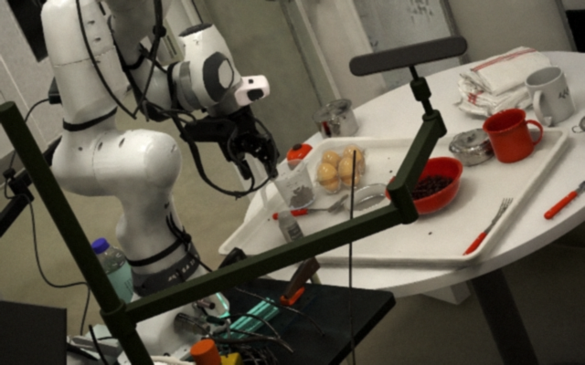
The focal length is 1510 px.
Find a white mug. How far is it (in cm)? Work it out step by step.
Pixel: (550, 87)
Edge pixels: (541, 68), (559, 122)
Apparent span = √((559 − 541)² + (122 − 68)²) = 57 px
Real span ≈ 12.4 cm
Distance = focal length × real span / apparent span = 1510 × 12.4 / 57 = 328.5 cm
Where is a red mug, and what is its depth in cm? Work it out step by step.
Pixel: (513, 143)
Edge pixels: (504, 110), (526, 157)
Apparent span = √((526 − 504)² + (157 − 110)²) = 52 px
Real span ≈ 11.1 cm
Distance = focal length × real span / apparent span = 1510 × 11.1 / 52 = 322.3 cm
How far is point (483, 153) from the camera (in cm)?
309.2
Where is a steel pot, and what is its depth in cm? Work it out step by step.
Pixel: (351, 127)
Edge pixels: (320, 135), (356, 119)
Apparent span = √((356 − 320)² + (135 − 119)²) = 39 px
Real span ≈ 8.9 cm
Distance = focal length × real span / apparent span = 1510 × 8.9 / 39 = 344.6 cm
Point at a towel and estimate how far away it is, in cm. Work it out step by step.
Pixel: (504, 78)
Edge pixels: (474, 85), (543, 55)
Apparent span = √((543 − 474)² + (85 − 55)²) = 75 px
Real span ≈ 16.7 cm
Distance = focal length × real span / apparent span = 1510 × 16.7 / 75 = 336.2 cm
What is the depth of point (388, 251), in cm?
294.5
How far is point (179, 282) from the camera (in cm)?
259.9
